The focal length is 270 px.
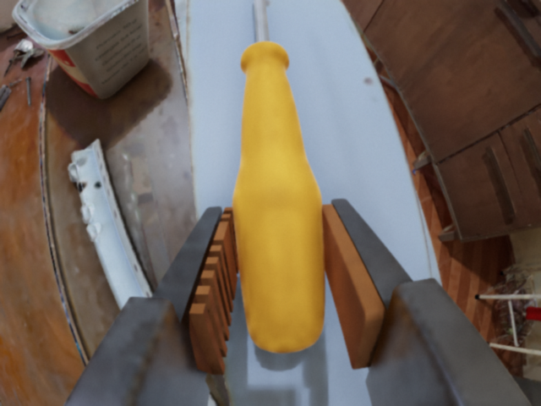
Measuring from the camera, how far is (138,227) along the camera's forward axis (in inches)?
6.71

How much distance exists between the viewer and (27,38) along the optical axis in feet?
0.607

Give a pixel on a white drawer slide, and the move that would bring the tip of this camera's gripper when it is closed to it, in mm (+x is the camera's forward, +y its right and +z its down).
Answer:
(119, 271), offset (86, -101, 38)

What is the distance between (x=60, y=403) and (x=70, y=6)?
0.338 metres

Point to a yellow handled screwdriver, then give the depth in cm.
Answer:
(275, 172), 6.3 cm

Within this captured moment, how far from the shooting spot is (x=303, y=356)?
0.096 m

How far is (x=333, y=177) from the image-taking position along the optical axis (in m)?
0.114

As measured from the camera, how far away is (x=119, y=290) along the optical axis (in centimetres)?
15.1

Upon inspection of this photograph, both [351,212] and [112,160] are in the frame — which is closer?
[351,212]

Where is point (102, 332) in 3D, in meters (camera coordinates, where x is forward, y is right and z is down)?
(0.149, -0.116, 0.090)

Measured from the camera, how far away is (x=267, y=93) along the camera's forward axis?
7.2 cm

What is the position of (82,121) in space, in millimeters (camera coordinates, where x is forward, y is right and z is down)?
(179, -153, -66)

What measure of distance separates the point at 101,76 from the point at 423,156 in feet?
4.549

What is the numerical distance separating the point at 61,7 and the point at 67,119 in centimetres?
11.1

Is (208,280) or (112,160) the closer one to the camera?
(208,280)

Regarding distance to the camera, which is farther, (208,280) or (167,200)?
(167,200)

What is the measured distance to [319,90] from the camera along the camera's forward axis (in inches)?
4.83

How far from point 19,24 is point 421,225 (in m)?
0.285

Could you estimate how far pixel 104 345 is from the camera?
0.076 feet
